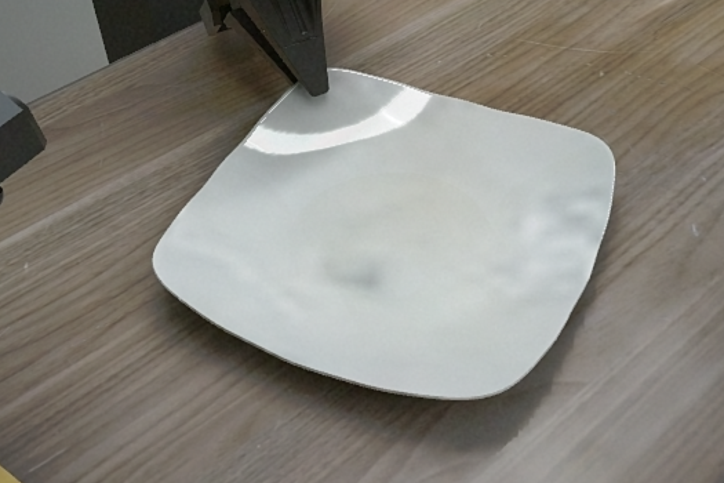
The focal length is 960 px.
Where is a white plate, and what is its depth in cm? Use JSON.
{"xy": [334, 250], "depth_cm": 51.1}
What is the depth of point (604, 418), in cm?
43.0
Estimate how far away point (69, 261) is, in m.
0.529
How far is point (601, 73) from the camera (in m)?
0.618
